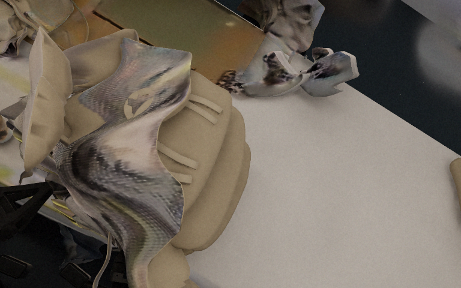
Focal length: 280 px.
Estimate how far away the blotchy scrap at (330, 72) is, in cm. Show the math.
Real size ≈ 24.8 cm
Endpoints: (300, 72), (358, 72)
Size in pixels = 358 − 300 = 58 px
Depth = focal length × real size / size in pixels = 280 × 24.8 / 58 = 119.7 cm
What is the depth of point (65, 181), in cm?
44.6
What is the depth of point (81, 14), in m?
0.995
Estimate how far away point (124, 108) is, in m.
0.536
